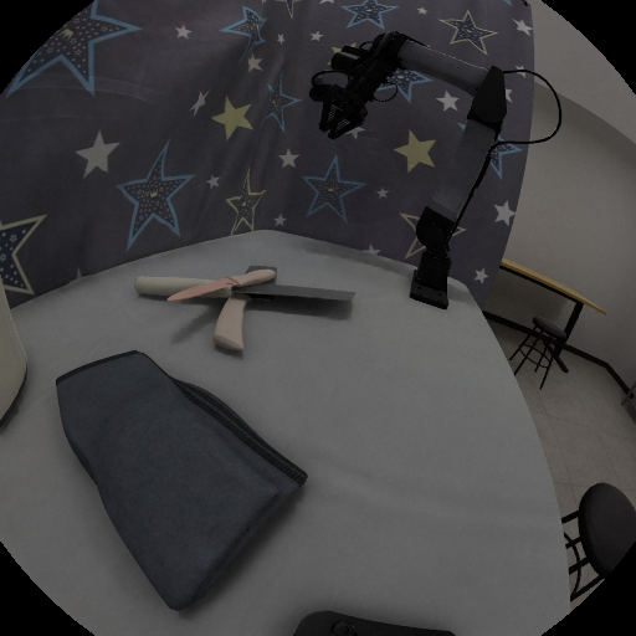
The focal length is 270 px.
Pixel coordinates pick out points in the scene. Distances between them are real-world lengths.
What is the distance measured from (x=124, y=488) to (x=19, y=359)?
6.23 inches

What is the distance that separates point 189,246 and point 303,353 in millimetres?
397

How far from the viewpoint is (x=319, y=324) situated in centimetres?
29.1

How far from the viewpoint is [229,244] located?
0.55 metres

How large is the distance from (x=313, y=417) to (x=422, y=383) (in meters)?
0.11

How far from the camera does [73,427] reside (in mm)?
92

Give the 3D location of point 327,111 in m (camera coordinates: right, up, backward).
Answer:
(0.018, 0.410, -0.420)

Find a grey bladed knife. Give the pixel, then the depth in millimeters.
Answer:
(229,329), 226 millimeters

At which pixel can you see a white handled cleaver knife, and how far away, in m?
[277, 292], 0.297 m

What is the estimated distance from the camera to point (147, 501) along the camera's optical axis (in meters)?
0.07

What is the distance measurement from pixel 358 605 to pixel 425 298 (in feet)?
1.36

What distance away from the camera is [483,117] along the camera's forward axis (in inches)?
11.75

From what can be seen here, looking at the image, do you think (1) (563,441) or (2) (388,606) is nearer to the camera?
(2) (388,606)

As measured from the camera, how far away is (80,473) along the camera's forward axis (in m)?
0.09

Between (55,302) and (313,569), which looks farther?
(55,302)

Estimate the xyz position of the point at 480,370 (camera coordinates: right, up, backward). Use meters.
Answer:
(0.181, -0.059, -0.257)

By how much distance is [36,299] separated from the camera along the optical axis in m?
0.21

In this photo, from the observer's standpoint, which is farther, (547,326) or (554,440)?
(547,326)

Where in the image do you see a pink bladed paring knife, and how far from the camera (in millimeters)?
(251,278), 311 millimeters

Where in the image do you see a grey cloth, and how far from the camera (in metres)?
[175,524], 0.067 metres

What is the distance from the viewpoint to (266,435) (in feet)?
0.50
